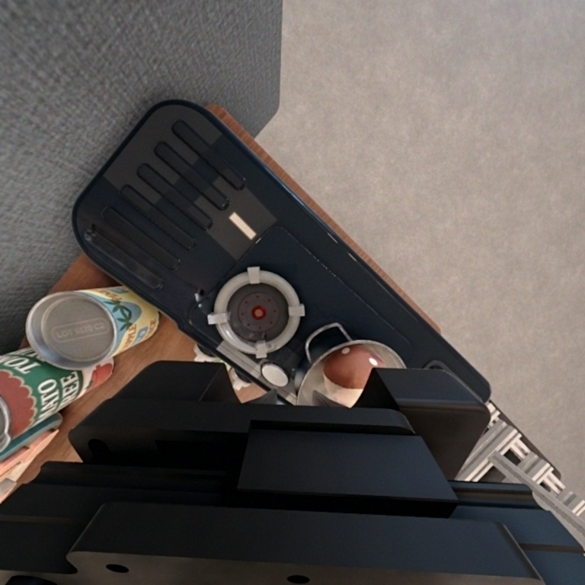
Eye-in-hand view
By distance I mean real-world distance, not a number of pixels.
Calculate the distance from point (31, 226) to point (290, 315). 22.7 cm
I need to know which is nearer the camera, point (36, 370) or point (266, 96). point (36, 370)
How far away from the viewer does point (31, 226) sit? 14.2 cm
I'd like the distance from the camera to point (327, 266). 17.0 cm
What's the z-distance of point (290, 315) from the camera? 16.3 cm
